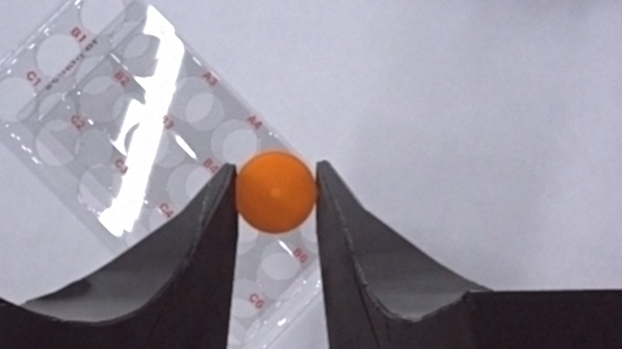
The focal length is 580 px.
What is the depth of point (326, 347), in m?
0.29
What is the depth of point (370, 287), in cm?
7.4
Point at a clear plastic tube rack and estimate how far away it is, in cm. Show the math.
Position in the image: (140, 117)
Edge pixels: (66, 210), (211, 65)
Size in the image = √((211 - 66)² + (210 - 65)²) = 205 px
True size ≈ 7.7 cm
Depth = focal length · true size / size in the image = 580 · 7.7 / 205 = 21.8 cm
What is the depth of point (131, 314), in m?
0.06
